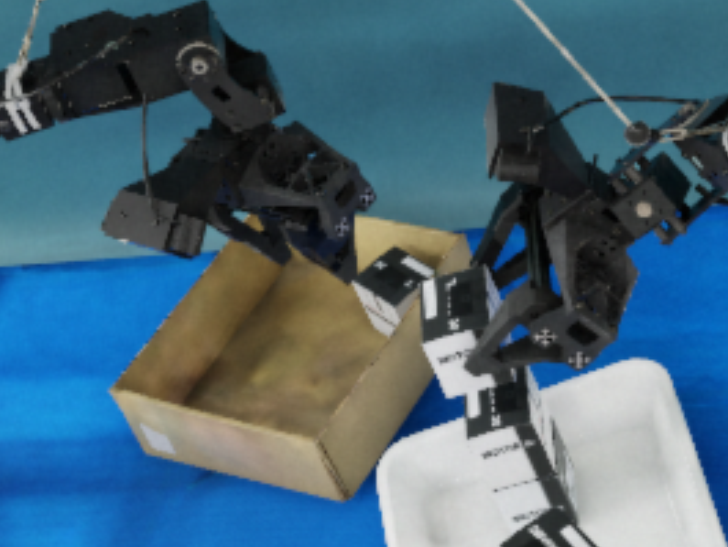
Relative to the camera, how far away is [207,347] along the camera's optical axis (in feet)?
5.603

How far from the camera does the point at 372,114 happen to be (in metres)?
1.691

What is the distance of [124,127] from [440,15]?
324 mm

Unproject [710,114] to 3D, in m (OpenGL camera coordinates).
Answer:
(0.205, 0.095, -1.211)

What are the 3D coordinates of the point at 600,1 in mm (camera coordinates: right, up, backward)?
(178, 206, -1548)

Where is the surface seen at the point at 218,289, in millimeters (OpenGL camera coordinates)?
(-119, -13, -1707)

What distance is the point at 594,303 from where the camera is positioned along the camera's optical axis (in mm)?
1279

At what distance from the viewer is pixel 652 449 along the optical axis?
58.08 inches

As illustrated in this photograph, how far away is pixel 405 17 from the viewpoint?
1611 mm

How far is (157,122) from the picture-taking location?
1.759 metres

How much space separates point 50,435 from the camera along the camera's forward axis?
67.95 inches

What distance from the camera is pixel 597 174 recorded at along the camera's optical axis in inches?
50.58

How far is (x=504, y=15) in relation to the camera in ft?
5.194
